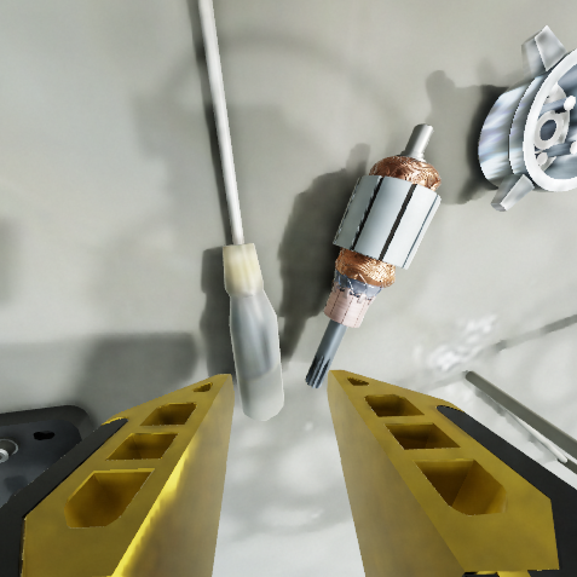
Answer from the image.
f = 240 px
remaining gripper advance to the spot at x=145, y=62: 6.1 cm.
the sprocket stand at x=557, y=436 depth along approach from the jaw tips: 1.7 cm.
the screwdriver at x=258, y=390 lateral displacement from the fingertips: Left by 1.1 cm.
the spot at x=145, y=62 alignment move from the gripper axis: Left by 5.5 cm / up by 11.5 cm.
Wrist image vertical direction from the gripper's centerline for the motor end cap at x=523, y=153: Up.
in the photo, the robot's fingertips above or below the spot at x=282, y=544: Above.
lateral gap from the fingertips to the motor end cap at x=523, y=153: Right by 10.8 cm.
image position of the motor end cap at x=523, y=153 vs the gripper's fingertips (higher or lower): Higher.
